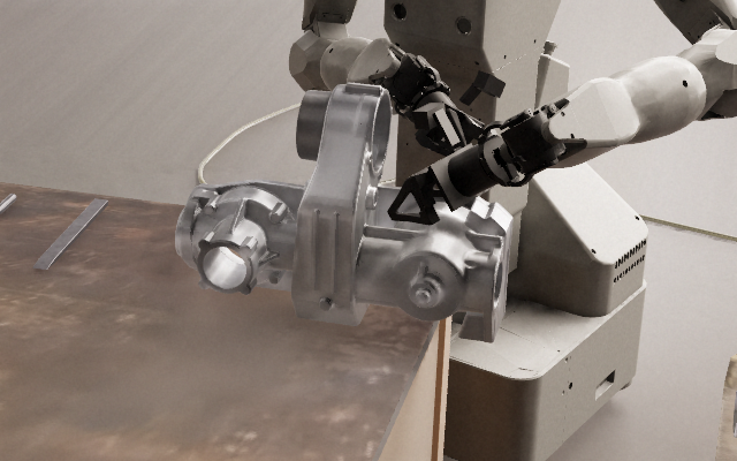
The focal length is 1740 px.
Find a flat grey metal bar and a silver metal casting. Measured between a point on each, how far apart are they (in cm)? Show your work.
Flat grey metal bar: pixel (53, 252), depth ≈ 262.7 cm
Silver metal casting: pixel (320, 229), depth ≈ 236.3 cm
Gap in the image plane ≈ 41.2 cm
Depth gap = 262.7 - 236.3 = 26.4 cm
Straight-line distance = √(gap in the image plane² + depth gap²) = √(41.2² + 26.4²) = 48.9 cm
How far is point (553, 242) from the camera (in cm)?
307.4
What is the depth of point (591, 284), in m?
3.05
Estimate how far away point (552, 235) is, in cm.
307.5
